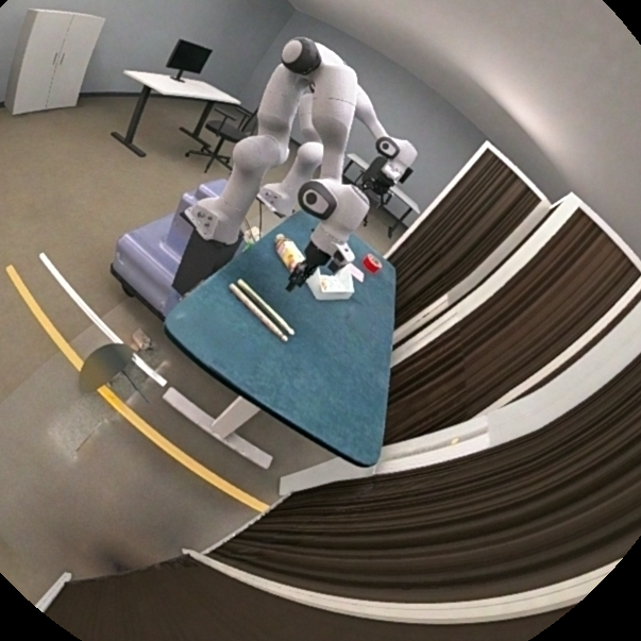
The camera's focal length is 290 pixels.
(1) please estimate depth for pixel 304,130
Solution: 107.8 cm
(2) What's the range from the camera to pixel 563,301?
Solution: 83.9 cm
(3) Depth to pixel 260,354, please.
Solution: 75.0 cm
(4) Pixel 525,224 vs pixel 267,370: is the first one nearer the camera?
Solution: No
